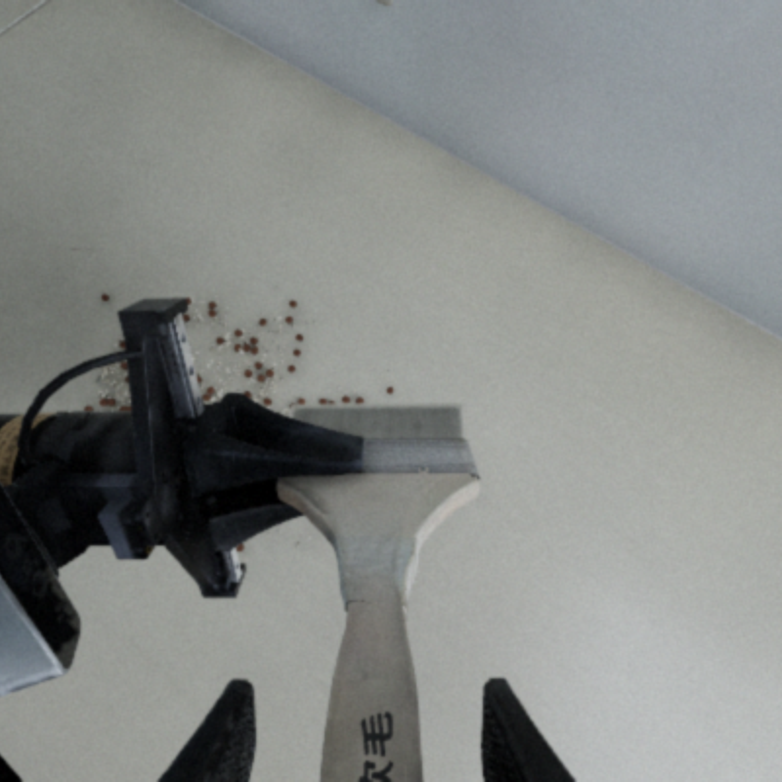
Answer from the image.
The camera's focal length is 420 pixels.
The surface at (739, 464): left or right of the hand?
From what I can see, right.
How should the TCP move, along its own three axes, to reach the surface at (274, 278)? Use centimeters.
The gripper should go 10 centimeters left, 14 centimeters up and 38 centimeters forward.
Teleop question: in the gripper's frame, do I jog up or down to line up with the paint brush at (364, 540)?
Move up.
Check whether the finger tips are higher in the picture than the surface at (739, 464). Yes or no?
No.
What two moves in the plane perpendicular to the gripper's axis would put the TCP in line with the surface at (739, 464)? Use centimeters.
To center the surface at (739, 464) on the tool axis, the gripper moves 34 centimeters right and 4 centimeters down.
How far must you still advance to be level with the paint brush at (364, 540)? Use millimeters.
52 millimeters more.
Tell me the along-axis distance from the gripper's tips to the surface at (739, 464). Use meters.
0.27 meters from the fingertips.
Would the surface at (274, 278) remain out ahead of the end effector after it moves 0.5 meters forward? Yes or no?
No
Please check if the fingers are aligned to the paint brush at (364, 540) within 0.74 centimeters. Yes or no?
No
